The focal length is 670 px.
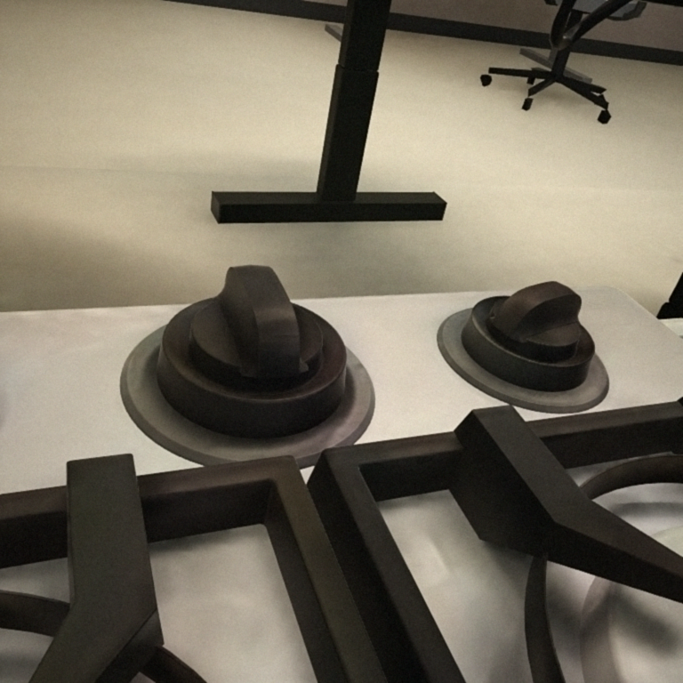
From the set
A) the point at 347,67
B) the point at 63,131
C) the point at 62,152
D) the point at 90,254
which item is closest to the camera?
the point at 90,254

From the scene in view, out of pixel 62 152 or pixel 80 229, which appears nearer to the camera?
pixel 80 229

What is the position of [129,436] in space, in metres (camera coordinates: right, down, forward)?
(-0.045, 0.020, 0.141)

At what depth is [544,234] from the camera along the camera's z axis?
72.37 inches

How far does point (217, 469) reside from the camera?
0.123 metres

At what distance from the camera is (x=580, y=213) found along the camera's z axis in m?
2.020

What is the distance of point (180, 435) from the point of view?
14.1 cm

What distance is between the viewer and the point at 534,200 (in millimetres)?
2046

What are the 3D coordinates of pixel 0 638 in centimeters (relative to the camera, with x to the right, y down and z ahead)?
(-5.2, 4.5, 10.2)

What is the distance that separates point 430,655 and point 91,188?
1.644 m

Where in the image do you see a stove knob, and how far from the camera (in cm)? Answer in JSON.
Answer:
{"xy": [557, 359], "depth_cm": 18.0}

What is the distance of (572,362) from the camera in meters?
0.179

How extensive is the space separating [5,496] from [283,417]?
55 mm

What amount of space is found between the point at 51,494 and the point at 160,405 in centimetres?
3.9

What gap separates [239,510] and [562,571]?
6.4cm

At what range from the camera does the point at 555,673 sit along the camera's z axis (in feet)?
0.328

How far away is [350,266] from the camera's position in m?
1.487

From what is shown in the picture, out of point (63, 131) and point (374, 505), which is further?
point (63, 131)
